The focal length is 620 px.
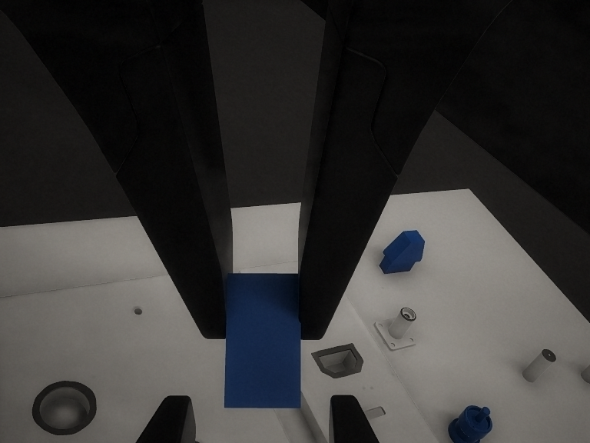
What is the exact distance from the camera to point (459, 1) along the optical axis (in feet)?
0.218

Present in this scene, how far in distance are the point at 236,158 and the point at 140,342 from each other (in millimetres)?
174

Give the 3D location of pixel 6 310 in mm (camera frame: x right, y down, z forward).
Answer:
(-115, 35, 244)

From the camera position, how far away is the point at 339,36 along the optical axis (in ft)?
0.257

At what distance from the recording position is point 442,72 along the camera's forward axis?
0.241 ft

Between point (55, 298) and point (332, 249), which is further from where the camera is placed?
point (55, 298)

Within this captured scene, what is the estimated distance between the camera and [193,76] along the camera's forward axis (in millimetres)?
90

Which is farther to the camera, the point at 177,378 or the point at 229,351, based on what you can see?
the point at 177,378

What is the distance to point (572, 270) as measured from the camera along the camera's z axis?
42.8cm

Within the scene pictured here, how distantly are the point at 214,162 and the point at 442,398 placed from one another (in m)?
0.233

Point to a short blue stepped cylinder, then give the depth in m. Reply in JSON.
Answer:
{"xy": [472, 417], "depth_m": 0.274}

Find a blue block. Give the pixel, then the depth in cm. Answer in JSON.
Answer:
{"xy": [256, 317], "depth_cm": 10.0}

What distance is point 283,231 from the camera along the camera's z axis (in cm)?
34.7

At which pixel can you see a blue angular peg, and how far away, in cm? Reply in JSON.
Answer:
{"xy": [406, 242], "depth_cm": 33.5}

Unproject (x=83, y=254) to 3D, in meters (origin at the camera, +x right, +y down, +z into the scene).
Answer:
(-0.099, 0.016, 0.289)

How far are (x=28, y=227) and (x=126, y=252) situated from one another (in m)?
0.046

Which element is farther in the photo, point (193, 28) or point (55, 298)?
point (55, 298)

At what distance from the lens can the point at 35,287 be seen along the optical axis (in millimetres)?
267

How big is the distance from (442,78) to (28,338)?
0.701 ft

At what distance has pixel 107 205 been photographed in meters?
0.330
